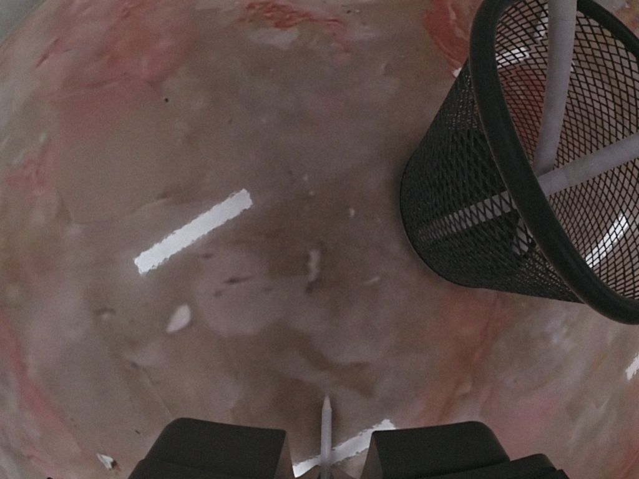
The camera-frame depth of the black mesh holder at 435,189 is 8.5 centimeters.
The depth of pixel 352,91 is 14.5 centimeters.
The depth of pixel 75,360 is 13.3 centimeters.
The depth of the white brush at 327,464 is 12.0 centimeters.
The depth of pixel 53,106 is 15.2 centimeters.
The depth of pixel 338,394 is 13.0 centimeters.
